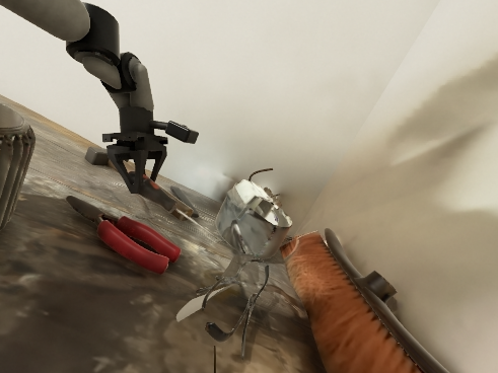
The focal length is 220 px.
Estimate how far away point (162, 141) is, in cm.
43.3
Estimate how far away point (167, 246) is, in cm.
31.5
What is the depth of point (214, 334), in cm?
19.8
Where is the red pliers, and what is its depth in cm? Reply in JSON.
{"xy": [147, 259], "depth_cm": 27.9}
